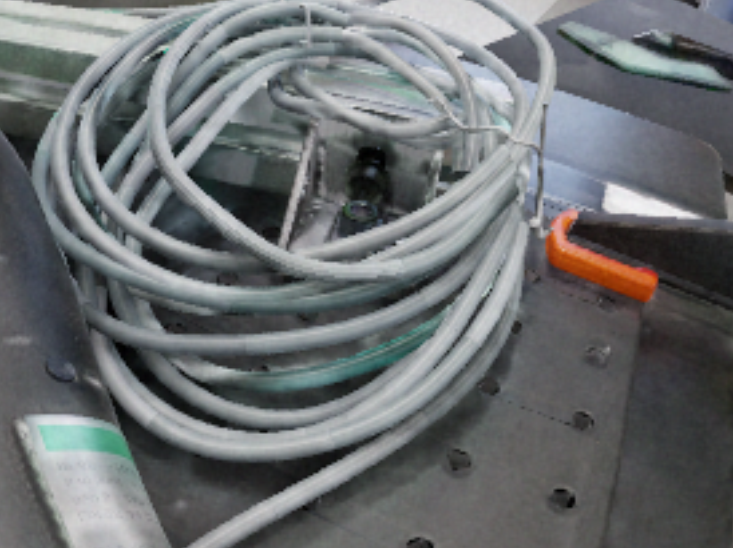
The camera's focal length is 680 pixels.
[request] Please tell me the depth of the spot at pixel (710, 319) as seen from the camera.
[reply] Approximately 22.0 centimetres.
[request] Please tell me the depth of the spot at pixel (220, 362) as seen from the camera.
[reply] Approximately 16.1 centimetres.
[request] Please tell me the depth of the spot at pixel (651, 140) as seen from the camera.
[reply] Approximately 32.8 centimetres.
